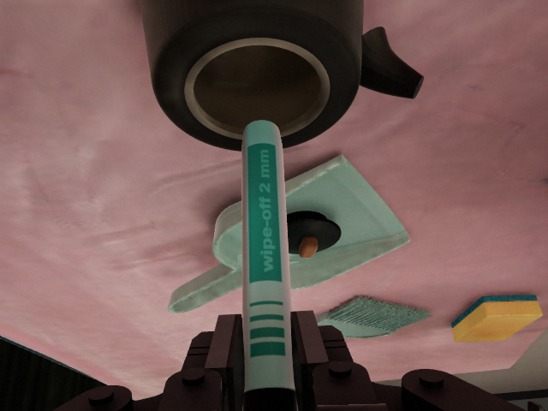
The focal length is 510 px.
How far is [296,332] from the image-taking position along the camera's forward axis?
0.444 feet

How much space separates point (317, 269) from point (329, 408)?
38.2 cm

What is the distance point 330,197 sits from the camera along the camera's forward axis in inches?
15.11

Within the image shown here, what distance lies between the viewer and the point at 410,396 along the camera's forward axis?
0.334 feet

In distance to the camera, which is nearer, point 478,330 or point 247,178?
point 247,178

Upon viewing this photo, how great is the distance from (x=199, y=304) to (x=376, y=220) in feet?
0.564

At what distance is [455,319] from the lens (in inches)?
26.18

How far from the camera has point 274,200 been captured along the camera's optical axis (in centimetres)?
18.2

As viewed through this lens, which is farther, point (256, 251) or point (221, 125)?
point (221, 125)

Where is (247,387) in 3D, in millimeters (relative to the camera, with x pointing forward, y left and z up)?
(151, 8, -54)

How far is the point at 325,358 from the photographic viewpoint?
0.120m

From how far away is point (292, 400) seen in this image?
149 millimetres

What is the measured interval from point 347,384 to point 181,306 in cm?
36.9

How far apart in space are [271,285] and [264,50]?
0.452 ft

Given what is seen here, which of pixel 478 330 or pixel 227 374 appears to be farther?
pixel 478 330

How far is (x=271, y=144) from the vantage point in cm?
19.5

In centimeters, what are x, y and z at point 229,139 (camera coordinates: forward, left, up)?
(23.4, 2.0, 3.0)
